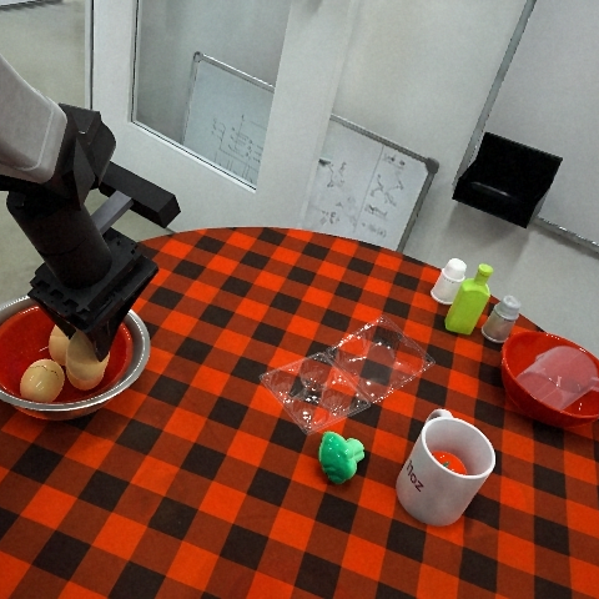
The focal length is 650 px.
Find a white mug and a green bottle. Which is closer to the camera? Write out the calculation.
White mug: pixel (429, 483), depth ≈ 69.9 cm
Green bottle: pixel (466, 308), depth ≈ 98.1 cm
Compare the depths: 69.9 < 98.1
Closer: white mug
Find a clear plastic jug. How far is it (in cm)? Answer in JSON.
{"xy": [557, 379], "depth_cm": 85.5}
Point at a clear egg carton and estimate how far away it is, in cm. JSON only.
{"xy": [326, 397], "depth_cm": 84.3}
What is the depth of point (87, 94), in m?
2.38
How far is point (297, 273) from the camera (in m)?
1.06
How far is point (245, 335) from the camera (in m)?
0.92
